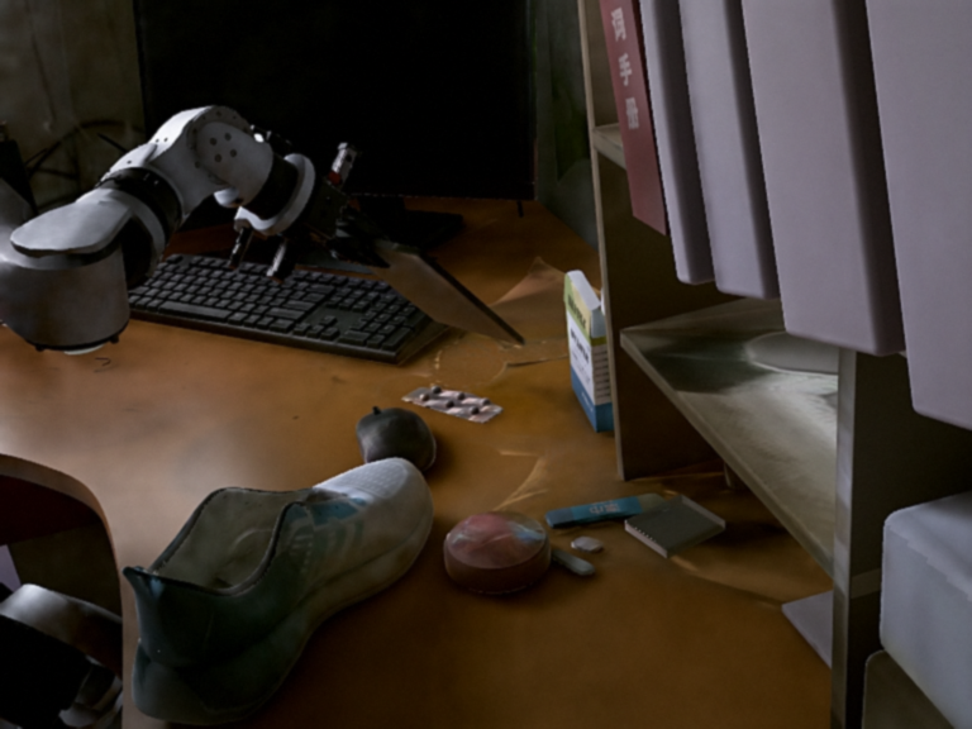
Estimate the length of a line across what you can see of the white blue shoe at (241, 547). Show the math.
Actual size ≈ 11.5 cm
Endpoints: (202, 502), (313, 630)
Size in the image = √((313 - 202)² + (630 - 502)²) = 169 px
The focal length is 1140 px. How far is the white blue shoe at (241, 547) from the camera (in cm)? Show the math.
Depth = focal length × actual size / size in the image = 1140 × 11.5 / 169 = 77.6 cm
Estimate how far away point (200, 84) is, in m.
1.392
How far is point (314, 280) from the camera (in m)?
1.308
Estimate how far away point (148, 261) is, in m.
0.730
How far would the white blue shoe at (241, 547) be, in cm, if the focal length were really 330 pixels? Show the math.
Depth = focal length × actual size / size in the image = 330 × 11.5 / 169 = 22.5 cm
